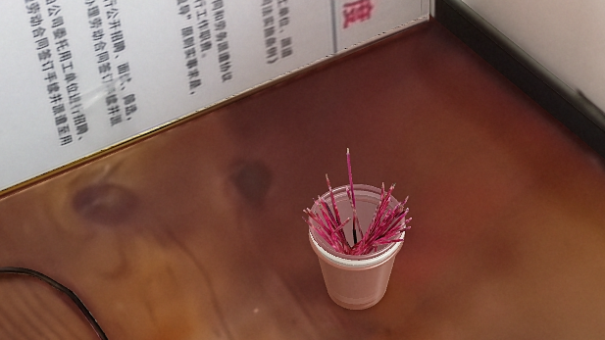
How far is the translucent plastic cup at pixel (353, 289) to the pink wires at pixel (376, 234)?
The Euclidean distance from the translucent plastic cup at pixel (353, 289) to the pink wires at pixel (376, 234) measures 5 centimeters.
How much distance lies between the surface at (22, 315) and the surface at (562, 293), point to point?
The straight-line distance between the surface at (22, 315) and the surface at (562, 293) is 39 centimeters.
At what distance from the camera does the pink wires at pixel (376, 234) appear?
Measured from the camera, the pink wires at pixel (376, 234) is 91 centimeters away.
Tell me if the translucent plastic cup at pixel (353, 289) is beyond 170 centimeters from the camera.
Nope
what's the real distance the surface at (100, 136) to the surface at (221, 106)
The estimated distance from the surface at (221, 106) to the surface at (100, 136) is 11 centimeters.
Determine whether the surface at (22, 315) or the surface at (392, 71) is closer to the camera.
The nearer to the camera, of the surface at (22, 315) and the surface at (392, 71), is the surface at (22, 315).
